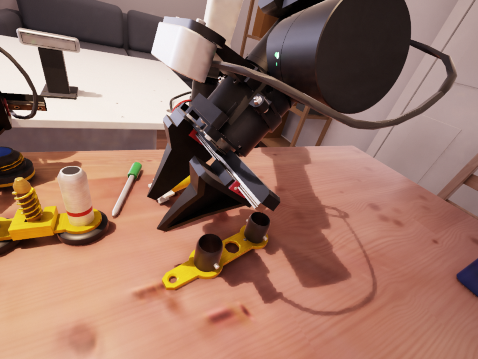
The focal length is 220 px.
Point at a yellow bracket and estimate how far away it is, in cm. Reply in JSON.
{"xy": [212, 255], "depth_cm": 21.5}
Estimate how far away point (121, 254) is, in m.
0.228
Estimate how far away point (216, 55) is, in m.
0.147
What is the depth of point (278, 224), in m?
0.321
